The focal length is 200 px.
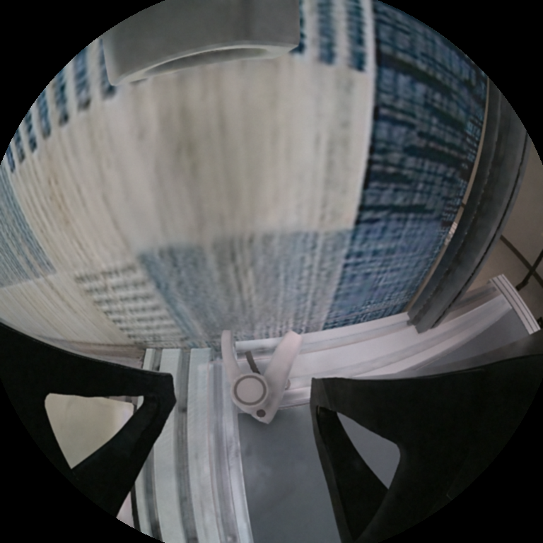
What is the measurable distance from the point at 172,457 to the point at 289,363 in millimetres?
118

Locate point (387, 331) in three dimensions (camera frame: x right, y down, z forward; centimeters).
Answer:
(11.9, 6.2, 17.7)

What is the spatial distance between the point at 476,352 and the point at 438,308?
9.6 cm

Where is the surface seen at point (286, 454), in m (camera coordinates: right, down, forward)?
(0.010, 0.124, 0.096)

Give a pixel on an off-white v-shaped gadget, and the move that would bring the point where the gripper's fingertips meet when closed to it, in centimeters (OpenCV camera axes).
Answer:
(244,390), offset (-0.4, 2.6, 4.2)

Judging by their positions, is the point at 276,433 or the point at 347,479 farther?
the point at 276,433

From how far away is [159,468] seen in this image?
0.08 meters

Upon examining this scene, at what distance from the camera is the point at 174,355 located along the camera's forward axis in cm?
15.5

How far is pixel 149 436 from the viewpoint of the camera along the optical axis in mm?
42

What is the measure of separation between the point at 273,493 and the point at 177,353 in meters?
0.14

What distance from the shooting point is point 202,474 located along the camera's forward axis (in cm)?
8.3

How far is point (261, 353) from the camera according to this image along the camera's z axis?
0.555 feet

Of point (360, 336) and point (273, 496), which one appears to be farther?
point (360, 336)

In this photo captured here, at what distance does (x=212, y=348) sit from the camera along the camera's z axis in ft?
0.53

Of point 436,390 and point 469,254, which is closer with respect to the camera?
point 436,390

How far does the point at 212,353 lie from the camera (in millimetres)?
160

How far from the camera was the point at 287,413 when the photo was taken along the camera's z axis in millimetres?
120

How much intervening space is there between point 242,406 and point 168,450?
7.9 centimetres
